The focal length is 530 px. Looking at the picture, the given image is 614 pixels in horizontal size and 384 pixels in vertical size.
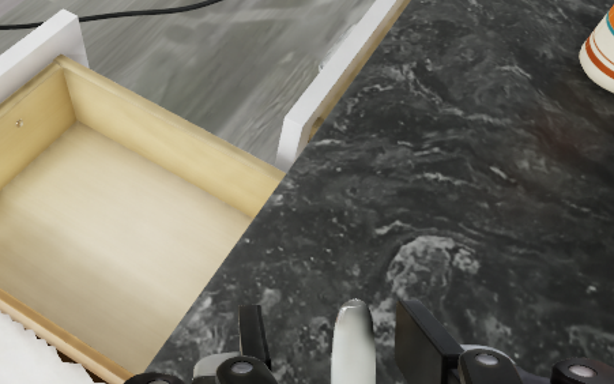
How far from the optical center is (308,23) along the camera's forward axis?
182.4cm

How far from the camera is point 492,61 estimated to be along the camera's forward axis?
1.559ft

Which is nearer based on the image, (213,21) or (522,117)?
(522,117)

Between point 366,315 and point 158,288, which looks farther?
point 158,288

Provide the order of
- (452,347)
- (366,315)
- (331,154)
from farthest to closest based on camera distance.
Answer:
1. (331,154)
2. (366,315)
3. (452,347)

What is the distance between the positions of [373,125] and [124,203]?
253 millimetres

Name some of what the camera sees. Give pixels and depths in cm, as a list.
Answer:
- utensil [346, 358]: 16.4 cm

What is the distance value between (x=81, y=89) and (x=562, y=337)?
450 millimetres

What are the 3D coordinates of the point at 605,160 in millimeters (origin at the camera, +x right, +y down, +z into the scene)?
(224, -24, 430)

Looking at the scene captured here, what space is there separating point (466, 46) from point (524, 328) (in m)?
0.25

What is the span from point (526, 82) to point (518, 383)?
40.0cm

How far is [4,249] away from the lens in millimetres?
453

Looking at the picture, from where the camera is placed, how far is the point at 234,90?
1.59m

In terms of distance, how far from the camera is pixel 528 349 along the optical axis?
32.8 cm

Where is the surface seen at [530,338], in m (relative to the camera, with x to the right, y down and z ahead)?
(0.133, 0.088, 0.332)

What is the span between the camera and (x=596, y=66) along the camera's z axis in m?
0.47

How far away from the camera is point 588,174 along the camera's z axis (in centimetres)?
41.8

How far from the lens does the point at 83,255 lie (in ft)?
1.52
